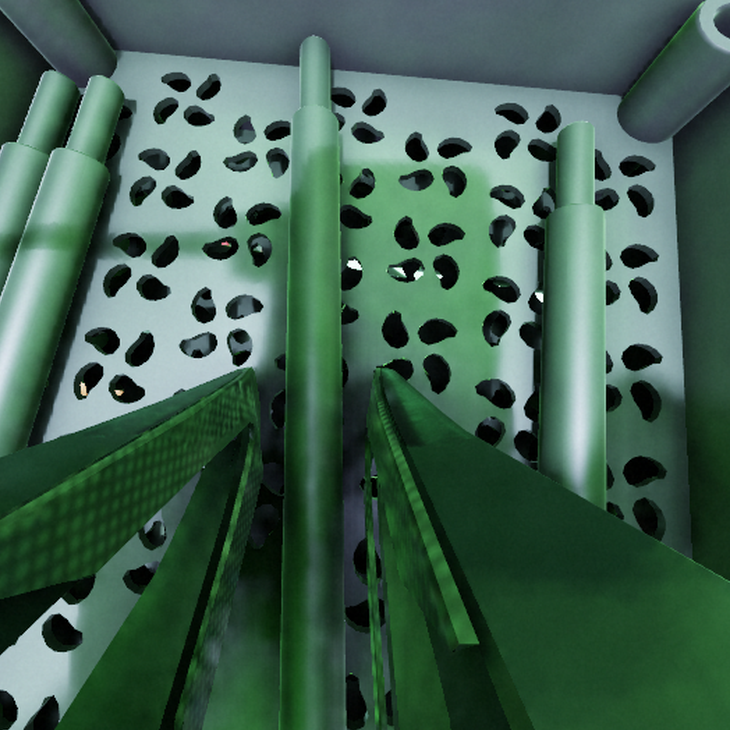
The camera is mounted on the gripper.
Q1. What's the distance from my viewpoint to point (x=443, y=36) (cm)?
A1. 8.1

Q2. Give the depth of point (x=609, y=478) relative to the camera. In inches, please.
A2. 3.2

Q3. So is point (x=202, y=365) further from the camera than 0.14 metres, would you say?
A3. No

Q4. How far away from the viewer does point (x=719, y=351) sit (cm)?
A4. 7.5

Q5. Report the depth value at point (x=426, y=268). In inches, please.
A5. 3.4

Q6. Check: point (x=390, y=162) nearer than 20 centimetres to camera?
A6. Yes

